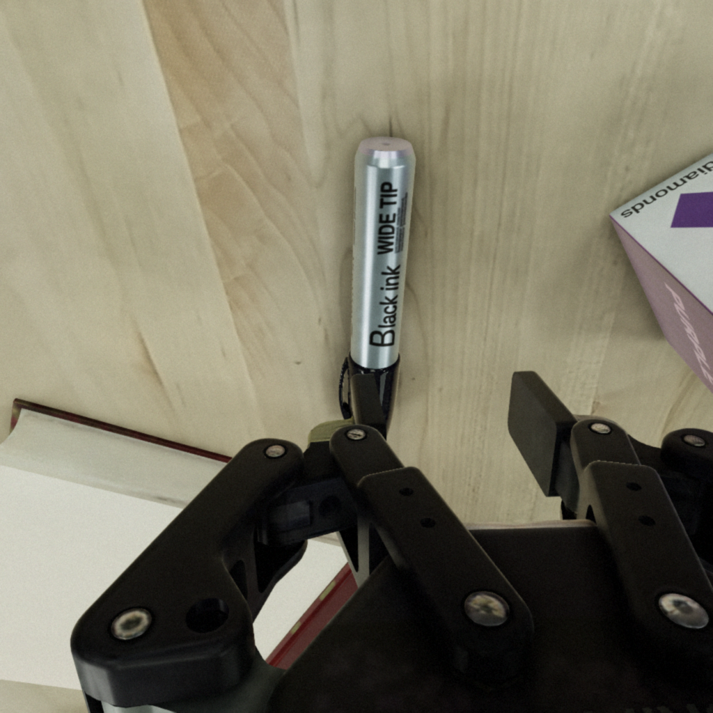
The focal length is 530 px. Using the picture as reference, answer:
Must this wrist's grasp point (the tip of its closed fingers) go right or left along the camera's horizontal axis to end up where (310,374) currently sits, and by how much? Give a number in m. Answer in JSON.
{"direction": "left", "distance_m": 0.049}

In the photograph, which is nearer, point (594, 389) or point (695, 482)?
point (695, 482)

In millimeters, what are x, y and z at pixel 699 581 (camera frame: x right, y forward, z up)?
(47, 73, -31)

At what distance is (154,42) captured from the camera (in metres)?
0.167

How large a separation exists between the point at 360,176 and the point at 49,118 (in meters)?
0.107

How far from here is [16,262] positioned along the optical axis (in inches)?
8.30

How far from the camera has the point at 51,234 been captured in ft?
0.671

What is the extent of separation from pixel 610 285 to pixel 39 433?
269 millimetres

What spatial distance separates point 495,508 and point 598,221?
18.7 cm

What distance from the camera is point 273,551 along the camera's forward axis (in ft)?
0.389

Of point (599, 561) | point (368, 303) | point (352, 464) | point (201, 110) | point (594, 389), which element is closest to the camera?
point (599, 561)

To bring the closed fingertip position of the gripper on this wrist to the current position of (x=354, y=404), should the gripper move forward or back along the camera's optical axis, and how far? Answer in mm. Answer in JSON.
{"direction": "back", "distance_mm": 25}

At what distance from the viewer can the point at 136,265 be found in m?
0.214

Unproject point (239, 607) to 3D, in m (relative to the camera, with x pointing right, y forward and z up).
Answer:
(-0.017, 0.076, -0.036)

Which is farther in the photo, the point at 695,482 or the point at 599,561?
the point at 695,482

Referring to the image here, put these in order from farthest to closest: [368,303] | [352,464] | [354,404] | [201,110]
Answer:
1. [368,303]
2. [201,110]
3. [354,404]
4. [352,464]

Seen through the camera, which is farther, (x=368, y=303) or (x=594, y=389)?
(x=594, y=389)

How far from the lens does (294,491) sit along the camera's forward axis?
0.114m

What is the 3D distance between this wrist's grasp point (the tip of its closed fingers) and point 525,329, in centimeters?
9.2

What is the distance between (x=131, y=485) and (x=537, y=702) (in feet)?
0.745

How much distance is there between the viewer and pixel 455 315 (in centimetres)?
23.6

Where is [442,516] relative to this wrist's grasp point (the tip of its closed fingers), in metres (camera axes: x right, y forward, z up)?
(-0.013, -0.084, -0.013)

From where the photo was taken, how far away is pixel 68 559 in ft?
0.908

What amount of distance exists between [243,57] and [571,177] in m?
0.125

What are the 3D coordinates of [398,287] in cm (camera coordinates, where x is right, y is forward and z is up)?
(1.6, 20.4, 2.6)

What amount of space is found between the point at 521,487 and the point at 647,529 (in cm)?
24.1

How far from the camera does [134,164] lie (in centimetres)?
19.0
